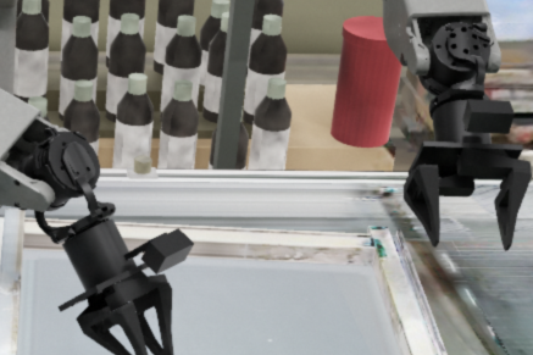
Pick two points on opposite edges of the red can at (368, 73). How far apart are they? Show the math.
Real span ≈ 28.4 cm
Endpoints: (360, 147), (375, 17)
Span in pixels = √((375 − 360)² + (147 − 17)²) = 131 px
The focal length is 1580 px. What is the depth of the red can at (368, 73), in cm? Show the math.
Distance from the camera = focal length × real span / span in pixels = 1580 × 28.4 / 131 = 342.5 cm
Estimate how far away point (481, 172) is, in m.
1.607
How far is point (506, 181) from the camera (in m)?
1.616
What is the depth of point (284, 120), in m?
3.387
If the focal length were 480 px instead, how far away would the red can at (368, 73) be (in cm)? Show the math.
Distance from the camera = focal length × real span / span in pixels = 480 × 28.4 / 131 = 104.1 cm
